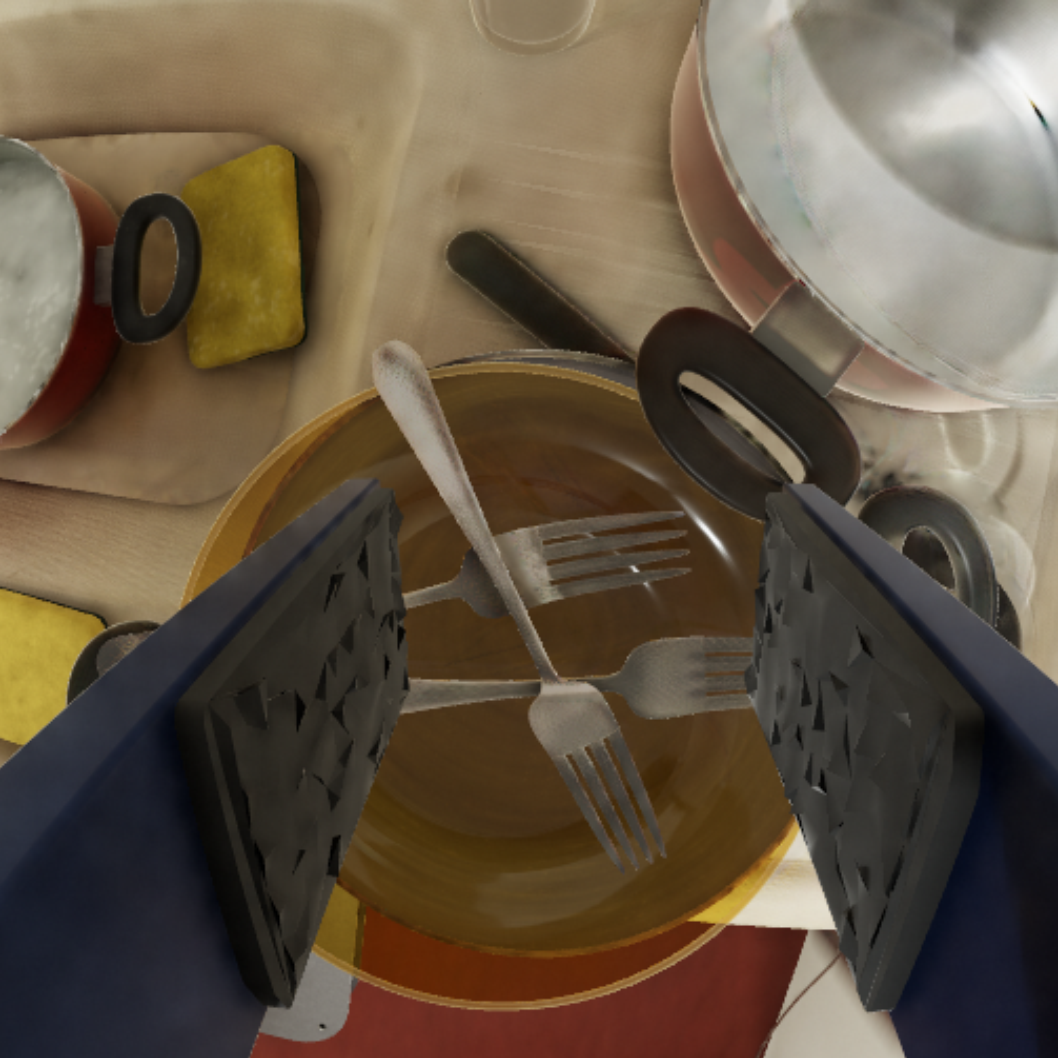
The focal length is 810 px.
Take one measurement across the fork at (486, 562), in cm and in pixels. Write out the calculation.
True span ≈ 18.7 cm
Edge pixels: (373, 353), (650, 864)
Span in pixels = √((650 - 373)² + (864 - 353)²) = 581 px
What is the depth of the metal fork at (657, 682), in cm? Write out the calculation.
True span ≈ 2.6 cm
Edge pixels: (657, 639), (657, 718)
Span in pixels = 718 - 639 = 79 px
Depth = focal length × true span / span in pixels = 810 × 2.6 / 79 = 26.7 cm
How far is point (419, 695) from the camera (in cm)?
25.0
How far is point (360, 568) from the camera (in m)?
0.073
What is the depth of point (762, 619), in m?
0.088
